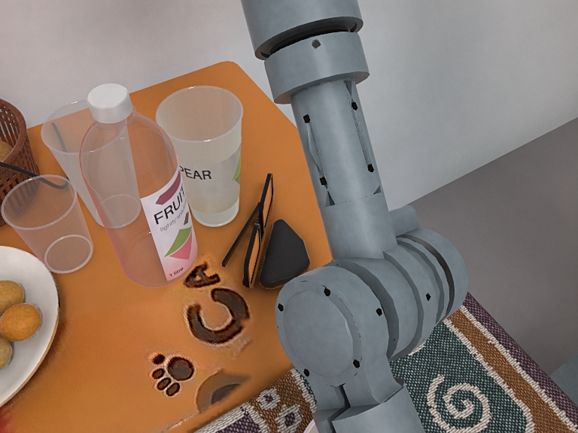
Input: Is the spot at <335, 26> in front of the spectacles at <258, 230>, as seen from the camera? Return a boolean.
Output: true
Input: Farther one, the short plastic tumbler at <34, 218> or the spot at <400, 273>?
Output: short plastic tumbler at <34, 218>
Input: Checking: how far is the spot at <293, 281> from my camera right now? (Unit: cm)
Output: 22.7
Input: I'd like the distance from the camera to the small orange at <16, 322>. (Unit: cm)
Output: 50.4
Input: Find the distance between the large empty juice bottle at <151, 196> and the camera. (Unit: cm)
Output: 45.9
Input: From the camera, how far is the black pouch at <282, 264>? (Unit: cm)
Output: 57.0
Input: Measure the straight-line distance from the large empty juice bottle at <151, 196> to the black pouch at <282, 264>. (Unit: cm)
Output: 17.2
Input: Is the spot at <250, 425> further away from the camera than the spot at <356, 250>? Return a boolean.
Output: true
